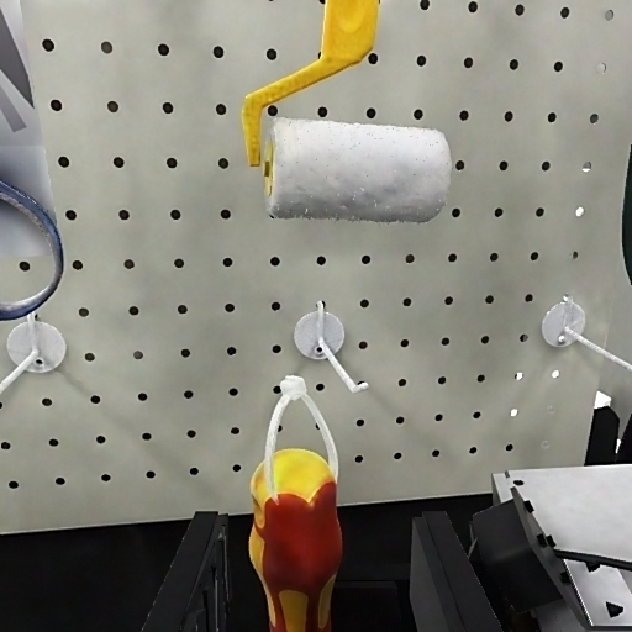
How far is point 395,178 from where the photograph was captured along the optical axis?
0.692ft

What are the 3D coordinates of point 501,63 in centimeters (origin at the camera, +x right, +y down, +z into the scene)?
(11.1, -15.0, 29.5)

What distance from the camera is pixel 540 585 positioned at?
0.499 ft

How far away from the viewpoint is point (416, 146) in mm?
214

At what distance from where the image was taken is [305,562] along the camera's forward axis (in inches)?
6.26

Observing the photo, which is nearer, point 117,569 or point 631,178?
point 631,178

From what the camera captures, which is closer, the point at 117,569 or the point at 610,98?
the point at 610,98

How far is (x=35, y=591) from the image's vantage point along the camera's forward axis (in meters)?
0.37

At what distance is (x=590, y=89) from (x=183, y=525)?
0.41 metres

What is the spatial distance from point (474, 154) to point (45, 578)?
429 mm

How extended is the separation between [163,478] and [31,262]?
163 millimetres

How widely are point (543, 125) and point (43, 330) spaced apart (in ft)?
1.09

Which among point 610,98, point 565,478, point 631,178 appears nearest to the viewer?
point 565,478

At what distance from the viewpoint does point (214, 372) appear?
0.32 m

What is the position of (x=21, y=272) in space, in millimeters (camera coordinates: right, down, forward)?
(-171, -25, 287)

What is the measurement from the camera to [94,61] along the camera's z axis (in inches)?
10.31

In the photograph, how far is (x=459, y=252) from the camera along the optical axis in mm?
323

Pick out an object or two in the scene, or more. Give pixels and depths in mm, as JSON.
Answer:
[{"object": "paint roller", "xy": [358, 174], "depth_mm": 207}]
